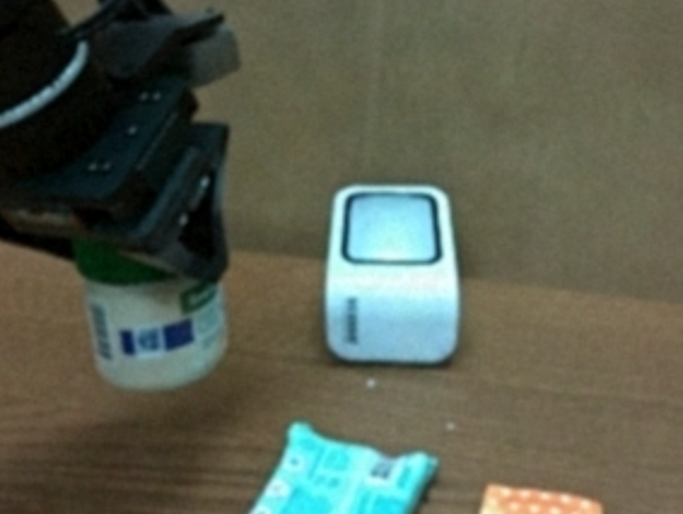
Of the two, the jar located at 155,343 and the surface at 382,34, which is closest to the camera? The jar located at 155,343 is the nearer one.
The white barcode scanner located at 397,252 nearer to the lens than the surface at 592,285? yes
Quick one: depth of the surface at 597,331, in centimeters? The camera is 50.0 centimeters from the surface at 597,331.
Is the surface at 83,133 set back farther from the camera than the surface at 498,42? no
